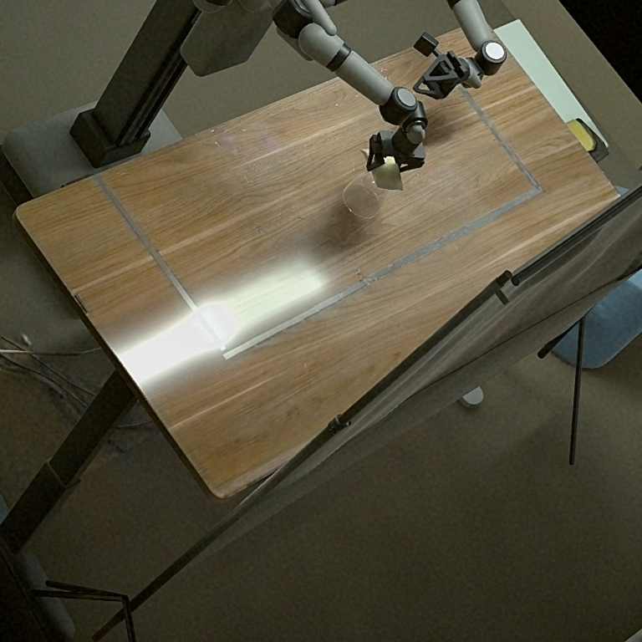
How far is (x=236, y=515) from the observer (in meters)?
3.94

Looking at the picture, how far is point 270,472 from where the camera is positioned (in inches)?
155.80

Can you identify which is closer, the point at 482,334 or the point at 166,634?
the point at 482,334

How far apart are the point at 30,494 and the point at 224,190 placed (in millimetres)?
809

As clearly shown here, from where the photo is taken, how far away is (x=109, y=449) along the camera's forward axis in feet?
15.97

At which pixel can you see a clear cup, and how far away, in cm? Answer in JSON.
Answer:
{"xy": [359, 196], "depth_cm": 437.9}

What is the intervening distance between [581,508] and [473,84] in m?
1.43

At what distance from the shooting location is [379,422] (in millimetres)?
4285

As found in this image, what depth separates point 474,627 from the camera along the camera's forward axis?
16.627ft

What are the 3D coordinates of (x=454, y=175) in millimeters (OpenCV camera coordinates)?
(310, -337, 4609)

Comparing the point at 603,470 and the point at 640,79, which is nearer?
the point at 640,79

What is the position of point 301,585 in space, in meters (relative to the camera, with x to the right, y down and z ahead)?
(-0.049, 0.655, 4.907)

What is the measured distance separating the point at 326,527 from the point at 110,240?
4.113 ft

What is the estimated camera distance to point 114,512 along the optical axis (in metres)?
4.78

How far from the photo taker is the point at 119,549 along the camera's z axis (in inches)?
186.50

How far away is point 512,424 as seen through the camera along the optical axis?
547.2 cm

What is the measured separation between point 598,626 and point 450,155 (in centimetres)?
140.9
